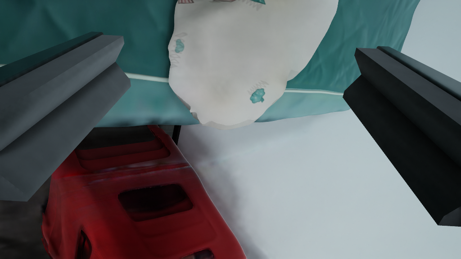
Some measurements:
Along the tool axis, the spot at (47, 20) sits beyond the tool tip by 30 mm.
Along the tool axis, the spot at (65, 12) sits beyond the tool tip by 36 mm.
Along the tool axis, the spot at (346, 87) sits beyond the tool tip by 247 mm.
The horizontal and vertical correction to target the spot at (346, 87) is 150 mm to the right and 114 mm down.
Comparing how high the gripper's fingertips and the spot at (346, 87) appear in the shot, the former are higher.
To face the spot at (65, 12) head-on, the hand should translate 92 mm to the left and 11 mm up.
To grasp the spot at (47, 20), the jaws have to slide left.
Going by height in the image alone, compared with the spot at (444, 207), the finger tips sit higher.
